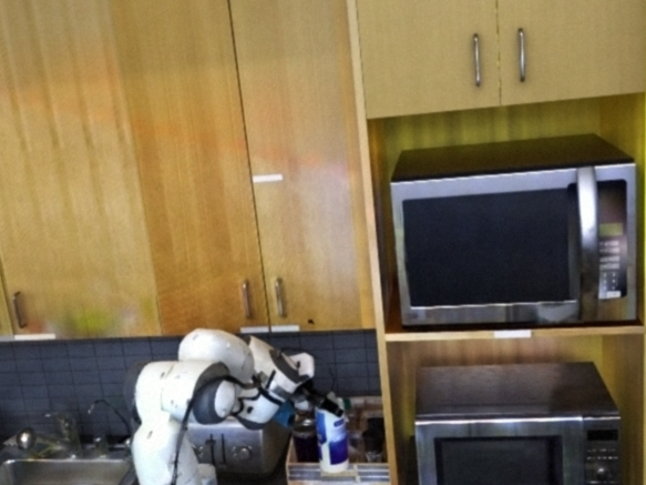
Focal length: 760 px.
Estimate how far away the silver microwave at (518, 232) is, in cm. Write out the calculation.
Actual size ≈ 50.7 cm
Opposite edges: (394, 241), (637, 224)
Apparent size = √((637 - 394)² + (241 - 224)²) = 244 px
Depth = focal length × actual size / apparent size = 760 × 50.7 / 244 = 157.9 cm
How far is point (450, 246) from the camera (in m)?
1.683
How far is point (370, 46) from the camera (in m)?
1.602
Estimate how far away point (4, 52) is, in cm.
196.0
